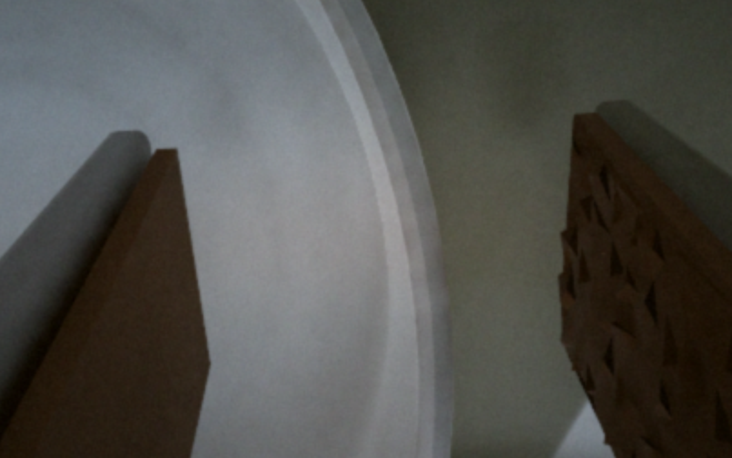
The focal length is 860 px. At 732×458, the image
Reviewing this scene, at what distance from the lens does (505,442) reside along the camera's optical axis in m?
0.14

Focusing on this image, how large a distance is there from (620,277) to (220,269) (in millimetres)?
79

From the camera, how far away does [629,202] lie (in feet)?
0.22

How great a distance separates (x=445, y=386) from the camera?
72 millimetres

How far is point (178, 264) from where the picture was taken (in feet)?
0.25

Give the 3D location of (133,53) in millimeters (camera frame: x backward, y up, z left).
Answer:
(-131, 27, 35)

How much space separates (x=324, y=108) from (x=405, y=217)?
5.2 cm

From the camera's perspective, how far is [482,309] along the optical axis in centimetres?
13.7

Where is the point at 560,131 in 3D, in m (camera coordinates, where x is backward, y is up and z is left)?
(-0.130, 0.015, -0.029)

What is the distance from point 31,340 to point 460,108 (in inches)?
3.64

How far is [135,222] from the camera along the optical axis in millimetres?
65

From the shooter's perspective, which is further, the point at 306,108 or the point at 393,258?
the point at 306,108

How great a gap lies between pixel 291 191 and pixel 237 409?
37 millimetres

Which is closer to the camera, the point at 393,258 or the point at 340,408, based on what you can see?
the point at 393,258

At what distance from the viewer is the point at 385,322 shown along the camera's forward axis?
113mm

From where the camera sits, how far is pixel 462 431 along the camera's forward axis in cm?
14.1

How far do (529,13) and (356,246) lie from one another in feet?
0.14

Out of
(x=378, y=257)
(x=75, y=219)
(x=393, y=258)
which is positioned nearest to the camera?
(x=75, y=219)

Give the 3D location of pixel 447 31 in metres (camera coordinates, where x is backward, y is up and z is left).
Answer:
(-0.130, 0.030, -0.012)

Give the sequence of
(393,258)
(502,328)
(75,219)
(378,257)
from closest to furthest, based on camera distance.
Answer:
(75,219), (393,258), (378,257), (502,328)

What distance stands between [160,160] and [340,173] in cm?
4.6

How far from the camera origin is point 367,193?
116 mm

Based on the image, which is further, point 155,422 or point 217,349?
point 217,349
